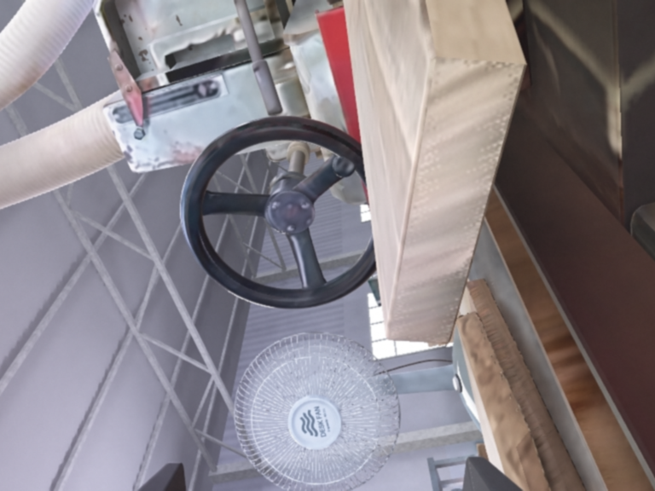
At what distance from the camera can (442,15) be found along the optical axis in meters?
0.126

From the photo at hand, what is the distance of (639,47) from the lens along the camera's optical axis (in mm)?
166

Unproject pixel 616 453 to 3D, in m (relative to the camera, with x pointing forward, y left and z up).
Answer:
(0.172, -0.083, -0.060)

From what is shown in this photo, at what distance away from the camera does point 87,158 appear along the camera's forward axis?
1157 mm

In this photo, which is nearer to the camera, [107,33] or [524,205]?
[524,205]

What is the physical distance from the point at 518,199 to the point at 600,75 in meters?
0.056

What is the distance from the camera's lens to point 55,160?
45.34 inches

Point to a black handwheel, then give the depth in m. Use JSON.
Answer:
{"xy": [288, 193], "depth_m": 0.617}

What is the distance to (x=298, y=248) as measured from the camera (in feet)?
2.140

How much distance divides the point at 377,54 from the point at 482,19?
0.270 feet

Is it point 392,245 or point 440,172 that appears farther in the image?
point 392,245

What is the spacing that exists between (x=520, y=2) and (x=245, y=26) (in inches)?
17.95

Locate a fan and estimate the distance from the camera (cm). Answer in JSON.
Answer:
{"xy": [318, 404], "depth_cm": 118.4}

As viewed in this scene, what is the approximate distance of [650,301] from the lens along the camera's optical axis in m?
0.160

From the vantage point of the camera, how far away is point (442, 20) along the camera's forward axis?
4.91 inches

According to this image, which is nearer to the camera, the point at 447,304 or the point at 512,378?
the point at 447,304

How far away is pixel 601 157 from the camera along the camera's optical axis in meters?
0.198

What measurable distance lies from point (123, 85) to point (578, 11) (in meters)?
0.638

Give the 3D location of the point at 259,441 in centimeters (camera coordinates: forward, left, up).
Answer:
(120.2, 13.9, -40.4)
